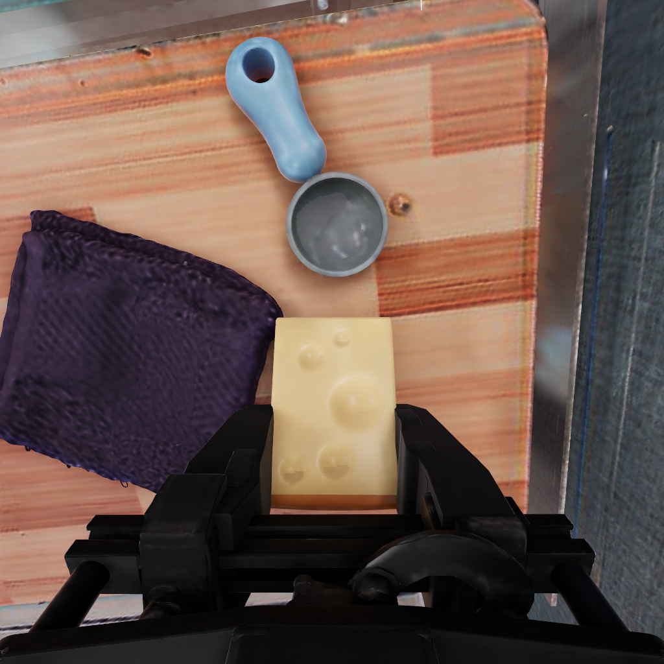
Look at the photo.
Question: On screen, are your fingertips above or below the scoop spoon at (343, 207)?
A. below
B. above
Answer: A

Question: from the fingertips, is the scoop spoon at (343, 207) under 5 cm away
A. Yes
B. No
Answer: B

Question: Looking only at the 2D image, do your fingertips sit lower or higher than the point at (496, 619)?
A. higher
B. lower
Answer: A

